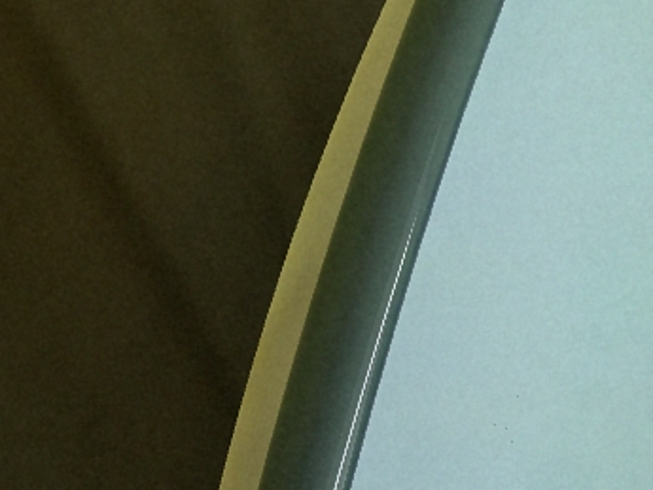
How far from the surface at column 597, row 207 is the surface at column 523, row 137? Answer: ~3.6 cm
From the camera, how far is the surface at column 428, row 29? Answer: ~6.5 cm
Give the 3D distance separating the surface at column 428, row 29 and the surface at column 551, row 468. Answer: ~12.0 cm
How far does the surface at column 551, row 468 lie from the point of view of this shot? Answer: ~17.7 cm
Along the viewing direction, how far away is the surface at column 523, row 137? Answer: ~13.7 cm
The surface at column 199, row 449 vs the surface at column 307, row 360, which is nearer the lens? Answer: the surface at column 307, row 360
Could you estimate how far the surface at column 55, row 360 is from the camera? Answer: ~9.7 cm
